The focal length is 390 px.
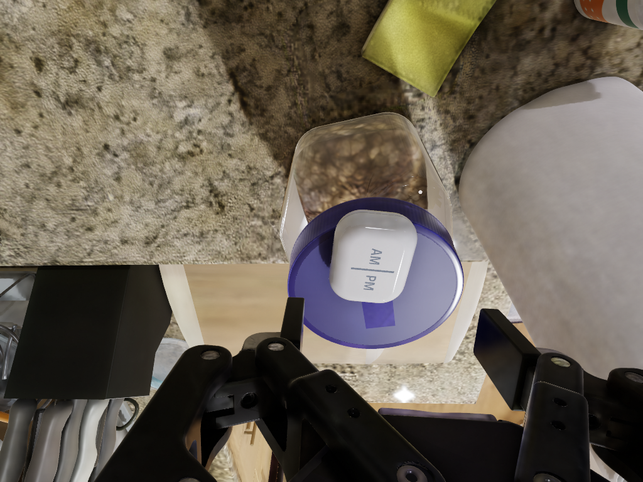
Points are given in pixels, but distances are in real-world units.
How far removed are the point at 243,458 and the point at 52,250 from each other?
1.054 m

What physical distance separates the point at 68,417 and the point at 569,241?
574mm

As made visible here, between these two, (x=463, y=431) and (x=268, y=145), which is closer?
(x=463, y=431)

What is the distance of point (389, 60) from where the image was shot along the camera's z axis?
312mm

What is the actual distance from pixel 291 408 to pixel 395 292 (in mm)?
137

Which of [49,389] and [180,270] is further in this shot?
[180,270]

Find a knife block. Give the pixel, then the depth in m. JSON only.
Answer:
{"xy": [113, 309], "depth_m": 0.497}

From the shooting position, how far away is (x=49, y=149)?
1.270 ft

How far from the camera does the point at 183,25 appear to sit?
320 mm

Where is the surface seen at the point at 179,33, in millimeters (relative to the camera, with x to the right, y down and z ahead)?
(-118, -173, 324)

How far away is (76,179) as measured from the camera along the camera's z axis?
0.405m

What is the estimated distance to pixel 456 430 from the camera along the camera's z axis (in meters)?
0.091

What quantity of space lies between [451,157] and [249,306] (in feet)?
1.302

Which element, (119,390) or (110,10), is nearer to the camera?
(110,10)

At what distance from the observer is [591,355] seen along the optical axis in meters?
0.187

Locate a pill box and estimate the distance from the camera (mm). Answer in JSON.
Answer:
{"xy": [372, 262], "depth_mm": 211}

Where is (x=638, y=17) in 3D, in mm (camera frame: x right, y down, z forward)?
(196, -139, 240)

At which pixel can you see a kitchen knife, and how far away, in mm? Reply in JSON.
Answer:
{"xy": [56, 417], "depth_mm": 463}

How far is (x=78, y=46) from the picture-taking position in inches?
13.06

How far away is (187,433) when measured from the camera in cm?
8.4
